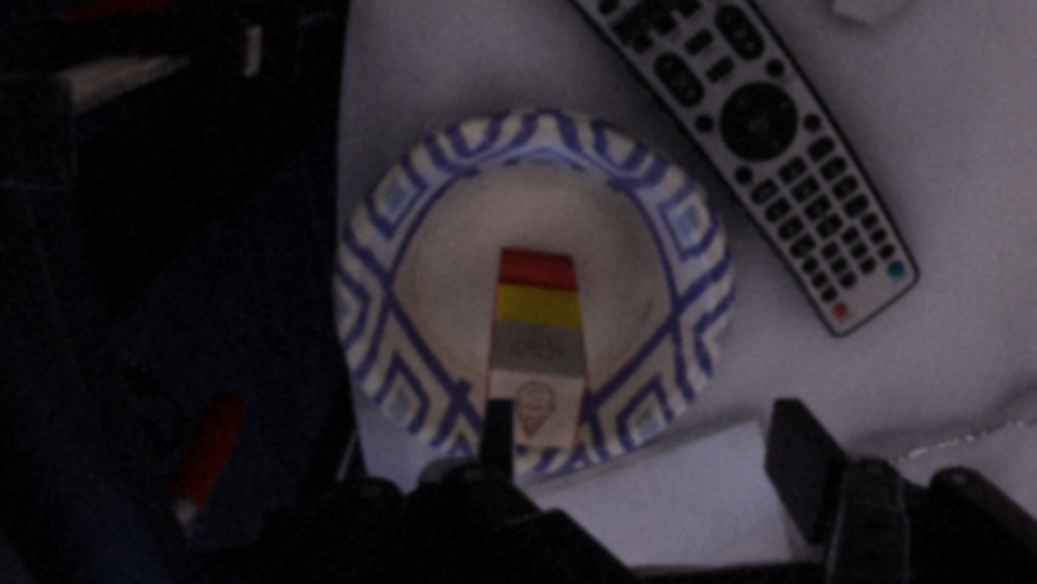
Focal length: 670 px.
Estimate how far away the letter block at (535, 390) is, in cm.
21.4
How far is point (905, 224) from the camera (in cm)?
25.8
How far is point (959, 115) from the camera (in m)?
0.228
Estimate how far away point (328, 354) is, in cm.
119.2
